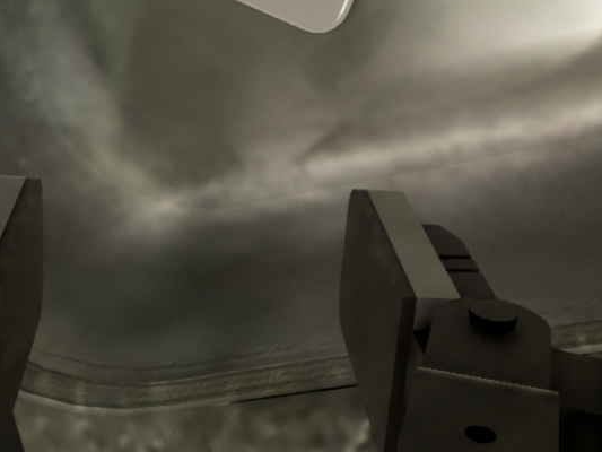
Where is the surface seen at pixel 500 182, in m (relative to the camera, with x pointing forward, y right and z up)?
(0.410, 0.072, 0.016)

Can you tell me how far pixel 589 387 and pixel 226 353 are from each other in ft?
0.796

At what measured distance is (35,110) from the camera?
17.10 inches

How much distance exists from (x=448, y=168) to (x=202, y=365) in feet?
0.420

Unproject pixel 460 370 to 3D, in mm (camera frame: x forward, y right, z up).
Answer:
(109, 15, -14)

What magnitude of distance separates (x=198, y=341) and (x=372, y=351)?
0.230 metres

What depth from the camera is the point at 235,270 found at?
1.346ft

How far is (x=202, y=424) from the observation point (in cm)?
32.4

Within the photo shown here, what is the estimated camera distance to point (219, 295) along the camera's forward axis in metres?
0.394

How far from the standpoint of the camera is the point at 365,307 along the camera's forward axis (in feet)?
0.478

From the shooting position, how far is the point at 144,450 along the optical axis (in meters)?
0.331

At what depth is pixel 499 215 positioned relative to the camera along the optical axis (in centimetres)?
39.6

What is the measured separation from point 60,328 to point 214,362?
2.28 inches

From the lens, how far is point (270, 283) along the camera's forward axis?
0.393 metres

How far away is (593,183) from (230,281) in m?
0.132

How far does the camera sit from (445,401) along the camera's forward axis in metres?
0.093

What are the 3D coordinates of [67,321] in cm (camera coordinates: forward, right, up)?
(37.5, -8.0, -3.3)

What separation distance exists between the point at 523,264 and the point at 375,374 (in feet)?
0.748
